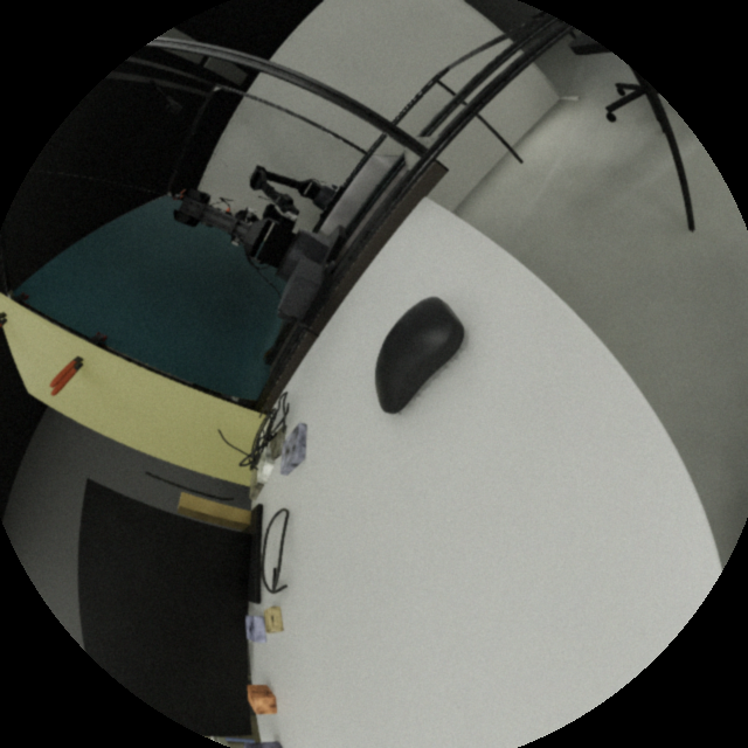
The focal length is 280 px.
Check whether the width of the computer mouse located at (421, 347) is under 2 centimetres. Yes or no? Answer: no
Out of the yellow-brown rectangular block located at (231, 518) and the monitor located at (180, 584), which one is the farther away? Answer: the yellow-brown rectangular block
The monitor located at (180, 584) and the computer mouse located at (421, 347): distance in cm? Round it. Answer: 54 centimetres
